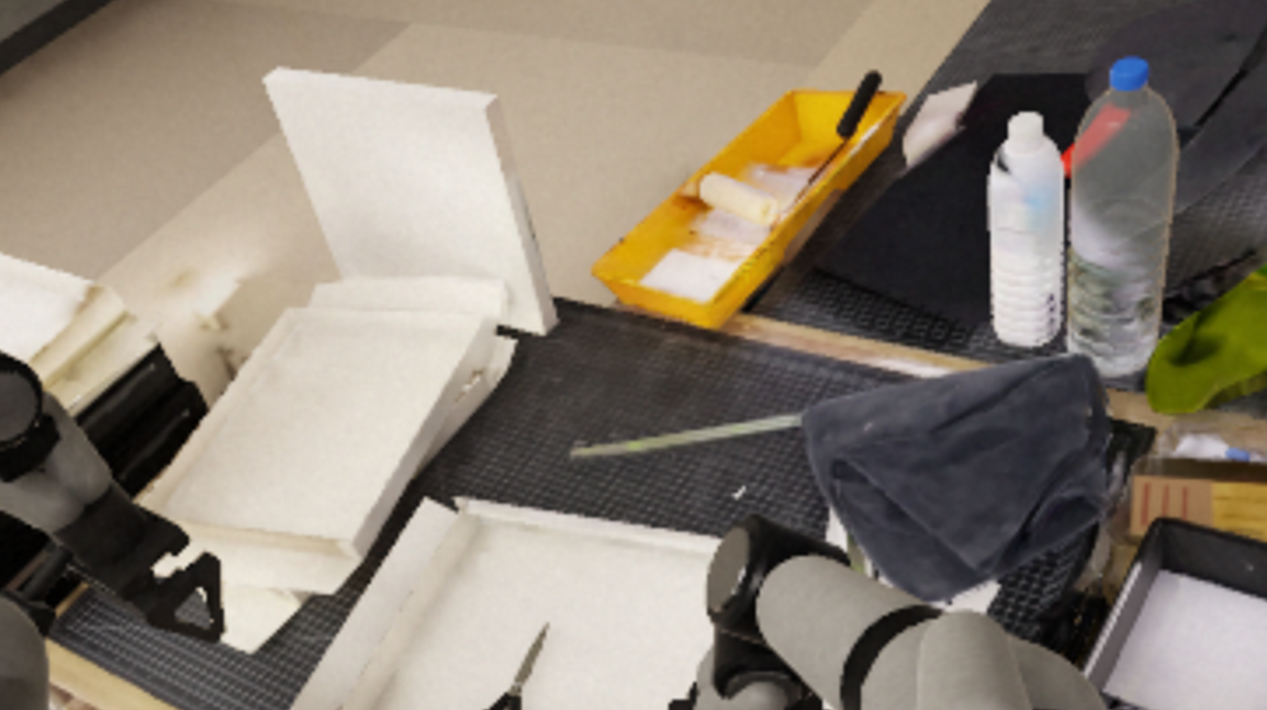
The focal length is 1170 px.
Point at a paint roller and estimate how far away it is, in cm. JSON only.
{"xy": [761, 201], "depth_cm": 126.7}
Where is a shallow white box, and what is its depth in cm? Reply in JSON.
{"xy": [628, 603], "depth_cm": 102.3}
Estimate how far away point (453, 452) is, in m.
1.20
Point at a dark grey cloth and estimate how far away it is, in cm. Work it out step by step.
Location: (904, 487)
Endpoints: (836, 515), (1105, 448)
Size in the image = sqrt((1105 - 836)^2 + (515 - 448)^2) = 277 px
True size: about 23.7 cm
Depth = focal length * true size / size in the image = 1170 * 23.7 / 277 = 100.1 cm
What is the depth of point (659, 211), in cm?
131.1
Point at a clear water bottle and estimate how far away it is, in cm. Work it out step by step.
Location: (1118, 194)
Endpoints: (1071, 228), (1168, 232)
Size in the image = sqrt((1168 - 1071)^2 + (232 - 228)^2) = 97 px
True size: about 7.6 cm
Depth = focal length * true size / size in the image = 1170 * 7.6 / 97 = 91.7 cm
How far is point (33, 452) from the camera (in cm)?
80.4
